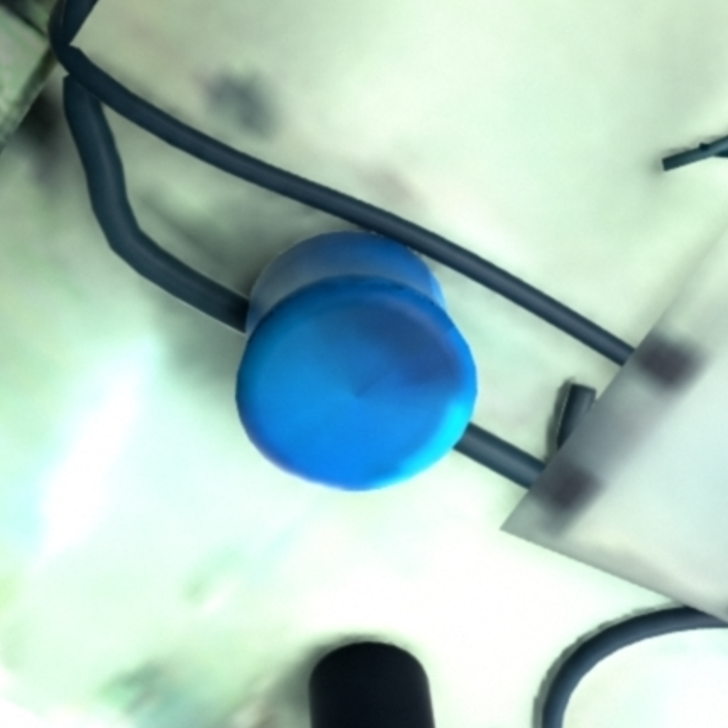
From the lens, the point at (542, 527) is about 23.5 cm away.
The 3D distance between the point at (513, 95) and the point at (584, 222) comes to 3.6 cm.
The distance separating the point at (588, 505) and the point at (46, 127) is roughly 16.9 cm.
The point at (513, 95) is at a depth of 18.8 cm.
Between the point at (579, 590) and the point at (584, 222), the one closer to the camera is the point at (584, 222).
The distance between the camera and the point at (588, 505) comes out to 23.2 cm.
